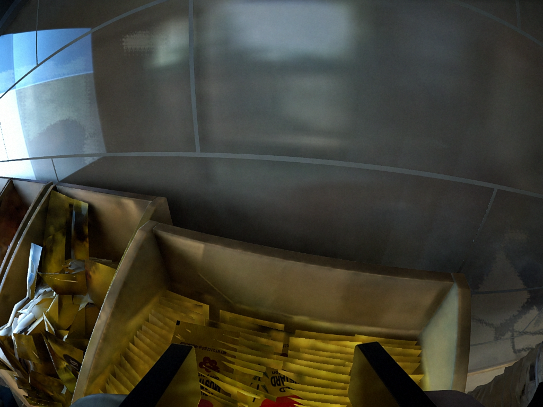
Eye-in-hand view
Query: If you stretched a string from the spot at pixel (520, 131) straight to the yellow sachet at (212, 353), how long would it be? Use mm. Spell it out.
Result: Two hundred twenty-one millimetres
Query: Length of the straight line joining the spot at pixel (471, 68) and the spot at pixel (485, 53)? Use mm. Spell it out.
Result: Sixteen millimetres
Query: Could you check which is nearer to the camera, the spot at pixel (18, 140) or the spot at pixel (211, 6)?
Result: The spot at pixel (211, 6)
Query: please estimate depth for the yellow sachet at (212, 353)
Use mm. Spell it out.
Result: Ninety-six millimetres
Query: Next: the spot at pixel (476, 363) or the spot at pixel (485, 53), which is closer to the camera?
Result: The spot at pixel (485, 53)
Query: Based on this photo, what's the distance between the spot at pixel (476, 363) and the spot at pixel (18, 140)? Use mm. Spell it out.
Result: Seven hundred forty-six millimetres
Query: Camera-to-spot at pixel (520, 131) range? Use mm. Spell it out.
Result: Eighty-seven millimetres
